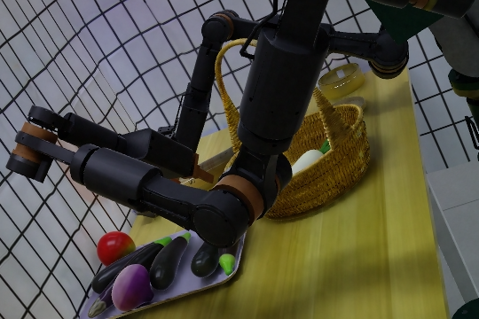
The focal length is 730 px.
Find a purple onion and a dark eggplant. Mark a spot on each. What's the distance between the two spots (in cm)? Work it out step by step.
Purple onion: at (130, 290), depth ≈ 114.2 cm
Dark eggplant: at (168, 254), depth ≈ 121.1 cm
Gap across the image ≈ 7.4 cm
Depth gap = 121.1 − 114.2 = 6.9 cm
Distance = √(gap across the image² + depth gap²) = √(7.4² + 6.9²) = 10.1 cm
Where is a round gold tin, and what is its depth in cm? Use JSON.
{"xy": [338, 88], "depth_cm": 155.3}
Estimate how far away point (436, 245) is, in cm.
96.6
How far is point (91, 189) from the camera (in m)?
0.945
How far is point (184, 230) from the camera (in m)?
1.330
